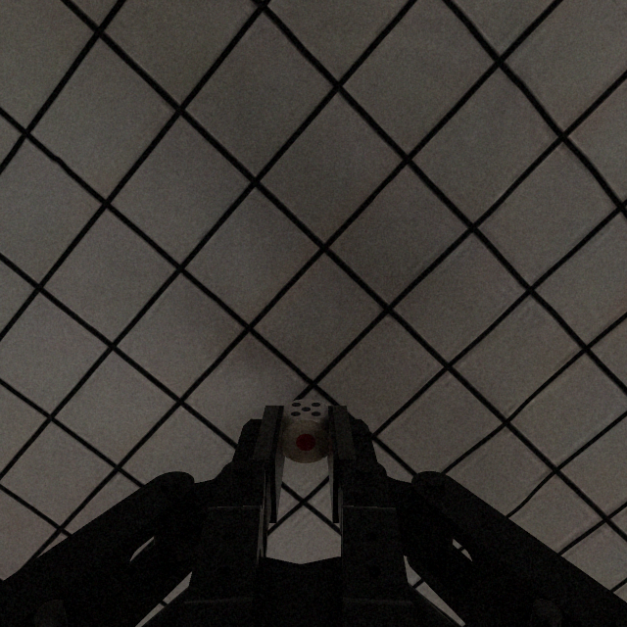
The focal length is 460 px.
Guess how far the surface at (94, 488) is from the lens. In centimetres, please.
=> Close to 22.1 centimetres.
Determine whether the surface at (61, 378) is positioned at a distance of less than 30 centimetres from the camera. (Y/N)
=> Y.
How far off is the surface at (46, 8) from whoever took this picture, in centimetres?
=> The surface at (46, 8) sits about 16.6 centimetres away.
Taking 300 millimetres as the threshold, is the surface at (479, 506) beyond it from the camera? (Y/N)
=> N.
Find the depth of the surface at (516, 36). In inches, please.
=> It's 6.7 inches away.
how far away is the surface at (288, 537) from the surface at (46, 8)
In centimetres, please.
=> They're about 24.3 centimetres apart.
